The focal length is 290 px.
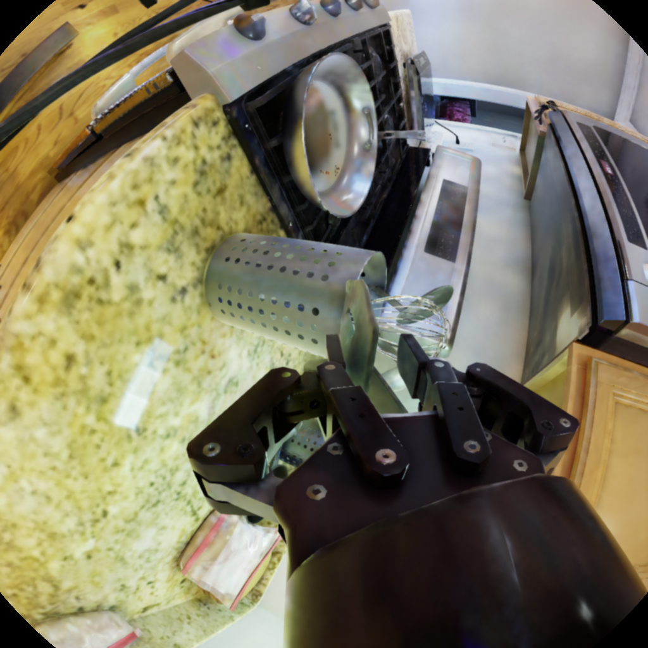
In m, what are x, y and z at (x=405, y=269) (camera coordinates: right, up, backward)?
(0.186, 0.123, -0.632)

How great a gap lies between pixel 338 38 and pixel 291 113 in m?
0.290

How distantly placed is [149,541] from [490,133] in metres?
1.912

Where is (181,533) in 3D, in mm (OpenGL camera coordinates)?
(-238, -351, -356)

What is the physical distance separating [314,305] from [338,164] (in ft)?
1.128

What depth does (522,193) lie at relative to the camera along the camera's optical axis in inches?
34.38

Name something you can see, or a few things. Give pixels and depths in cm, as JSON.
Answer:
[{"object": "metal utensil holder", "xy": [293, 327], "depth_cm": 27.2}, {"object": "stove grate", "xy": [302, 221], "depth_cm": 44.4}, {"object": "plastic bag", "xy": [221, 571], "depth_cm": 35.7}, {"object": "steel frying pan", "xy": [324, 145], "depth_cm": 40.7}]

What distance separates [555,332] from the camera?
0.437 m

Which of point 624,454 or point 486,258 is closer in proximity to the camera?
point 624,454

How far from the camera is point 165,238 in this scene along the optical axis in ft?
0.831

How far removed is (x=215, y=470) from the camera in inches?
2.71

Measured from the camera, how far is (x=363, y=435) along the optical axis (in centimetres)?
7.5

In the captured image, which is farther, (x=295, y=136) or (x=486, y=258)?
(x=486, y=258)

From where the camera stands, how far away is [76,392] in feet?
0.639

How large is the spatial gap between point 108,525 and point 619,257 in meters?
0.813

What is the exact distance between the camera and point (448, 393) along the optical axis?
0.307 ft

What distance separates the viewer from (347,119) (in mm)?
439

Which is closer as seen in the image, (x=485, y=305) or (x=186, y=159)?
(x=186, y=159)
